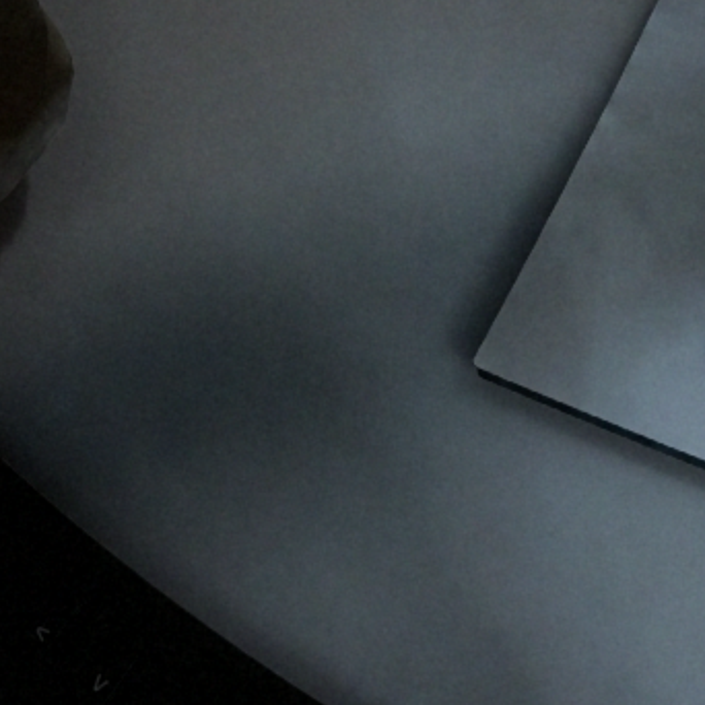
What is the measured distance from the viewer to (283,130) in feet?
0.757

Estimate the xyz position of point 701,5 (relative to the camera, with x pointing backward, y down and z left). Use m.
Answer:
(-0.210, -0.106, -0.108)

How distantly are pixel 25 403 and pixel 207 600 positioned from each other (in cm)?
7.9

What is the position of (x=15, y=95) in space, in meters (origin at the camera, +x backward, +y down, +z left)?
(-0.194, -0.067, 0.093)

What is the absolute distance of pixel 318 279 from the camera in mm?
205

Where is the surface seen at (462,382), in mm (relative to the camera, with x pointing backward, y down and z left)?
(-184, 7, -26)

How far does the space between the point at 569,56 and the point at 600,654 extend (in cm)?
16.8

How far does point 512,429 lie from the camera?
17.6 cm

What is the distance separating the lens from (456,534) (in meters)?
0.169

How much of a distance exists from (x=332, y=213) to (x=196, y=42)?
0.322 ft

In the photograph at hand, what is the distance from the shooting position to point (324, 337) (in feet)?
0.647

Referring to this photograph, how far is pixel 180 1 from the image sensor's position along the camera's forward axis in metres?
0.273

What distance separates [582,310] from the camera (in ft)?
0.582

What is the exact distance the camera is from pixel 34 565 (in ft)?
0.563

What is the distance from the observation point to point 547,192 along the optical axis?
0.201 metres
